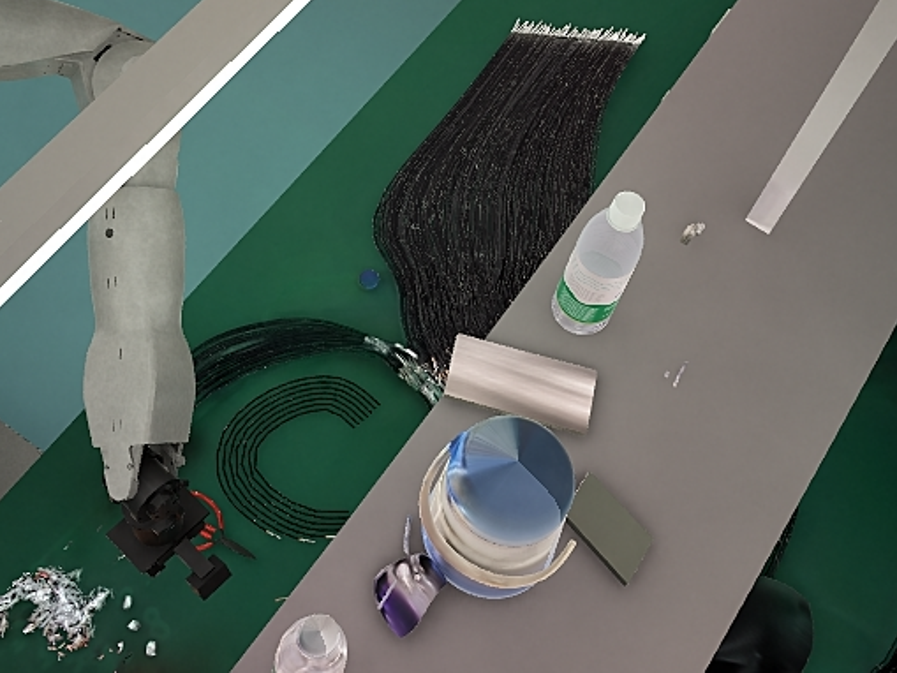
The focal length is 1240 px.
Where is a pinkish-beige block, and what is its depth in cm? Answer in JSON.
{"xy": [487, 369], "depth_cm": 130.4}
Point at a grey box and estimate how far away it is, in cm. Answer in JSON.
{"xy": [607, 539], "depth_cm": 121.9}
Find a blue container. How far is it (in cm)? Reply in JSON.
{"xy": [517, 568], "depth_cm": 111.8}
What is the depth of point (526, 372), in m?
1.30
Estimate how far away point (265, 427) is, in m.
1.75
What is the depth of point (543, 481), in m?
1.04
